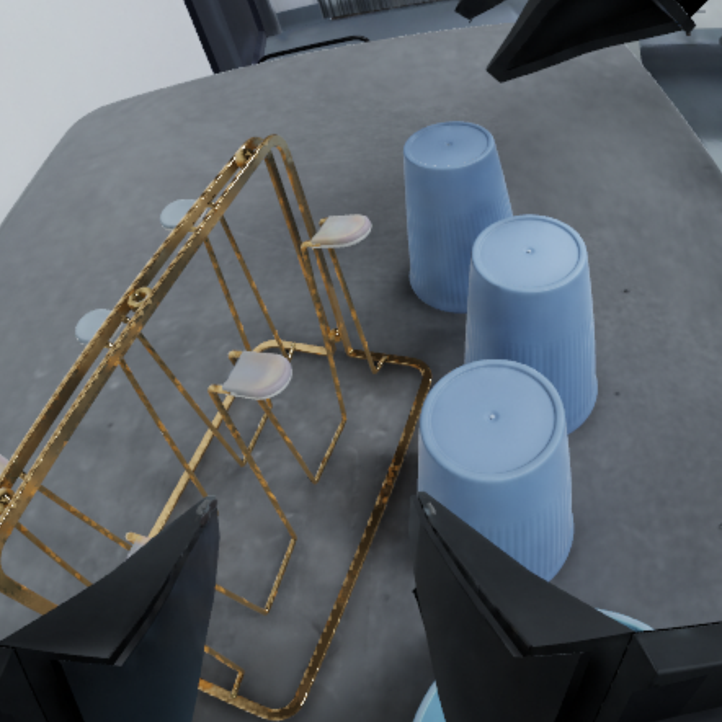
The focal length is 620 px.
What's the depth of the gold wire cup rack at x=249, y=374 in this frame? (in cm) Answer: About 22.2 cm.
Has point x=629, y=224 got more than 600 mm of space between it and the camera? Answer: No.
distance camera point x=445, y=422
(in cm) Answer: About 23.6 cm.
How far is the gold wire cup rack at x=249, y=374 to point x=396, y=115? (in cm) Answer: About 47.2 cm.
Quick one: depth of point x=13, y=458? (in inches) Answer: About 7.0 in.
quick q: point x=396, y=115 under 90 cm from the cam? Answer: Yes.
